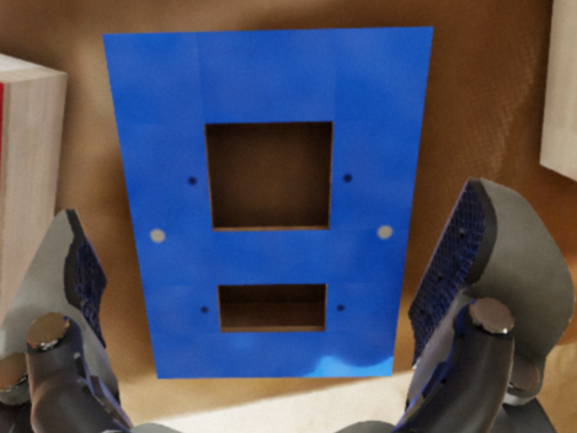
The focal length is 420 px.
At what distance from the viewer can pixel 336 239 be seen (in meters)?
0.127

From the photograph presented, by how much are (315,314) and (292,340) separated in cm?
2.9

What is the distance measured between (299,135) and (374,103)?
41 mm

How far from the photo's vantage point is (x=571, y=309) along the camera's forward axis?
0.271 feet

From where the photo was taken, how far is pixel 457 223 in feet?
0.345

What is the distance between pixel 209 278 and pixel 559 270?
0.297ft

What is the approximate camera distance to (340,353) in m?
0.144

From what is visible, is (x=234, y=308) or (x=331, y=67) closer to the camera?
(x=331, y=67)

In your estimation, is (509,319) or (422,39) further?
(422,39)

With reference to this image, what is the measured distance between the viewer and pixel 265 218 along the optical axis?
16.1 cm

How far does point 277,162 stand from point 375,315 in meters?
0.063

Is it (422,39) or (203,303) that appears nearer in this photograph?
(422,39)

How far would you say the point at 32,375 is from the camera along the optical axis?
7.5 cm

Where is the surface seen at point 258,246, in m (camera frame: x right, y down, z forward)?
(-0.009, 0.009, 0.127)

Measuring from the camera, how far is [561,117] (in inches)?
5.67

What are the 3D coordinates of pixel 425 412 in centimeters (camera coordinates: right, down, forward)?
(2.2, 3.1, 6.8)

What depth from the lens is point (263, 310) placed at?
17.0 centimetres

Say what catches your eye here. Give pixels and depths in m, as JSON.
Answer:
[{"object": "blue wooden block", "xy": [322, 218], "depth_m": 0.162}]
